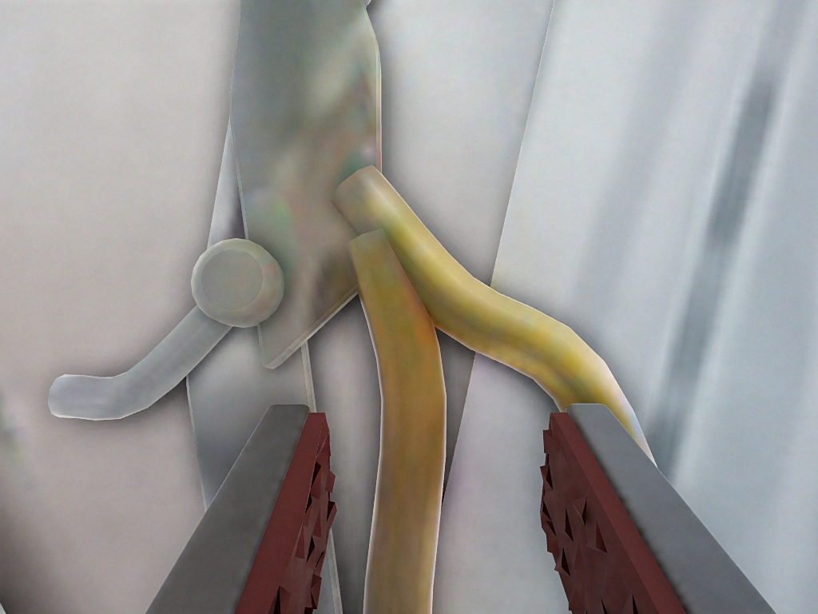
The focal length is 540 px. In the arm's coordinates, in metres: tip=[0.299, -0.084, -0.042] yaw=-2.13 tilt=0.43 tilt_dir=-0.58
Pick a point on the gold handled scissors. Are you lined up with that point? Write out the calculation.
Gold handled scissors: pixel (320, 223)
Spot straight below the gripper: (431, 452)
Error right in the image ≈ -0.019 m
Error up in the image ≈ 0.038 m
Image right, in the arm's axes = (cos(yaw), sin(yaw)) = (cos(-2.13), sin(-2.13)) = (-0.531, -0.848)
Image up, in the arm's axes = (-sin(yaw), cos(yaw)) = (0.848, -0.531)
Move = error right × image right + error up × image up = -0.019 × (-0.531, -0.848) + 0.038 × (0.848, -0.531) = (0.042, -0.004) m
New position = tip + move = (0.299, -0.084) + (0.042, -0.004) = (0.341, -0.088) m
Distance to move = √(0.042² + (-0.004)²) = 0.042 m
Lined up (within 0.02 m)? 0.042 ≥ 0.02, so no
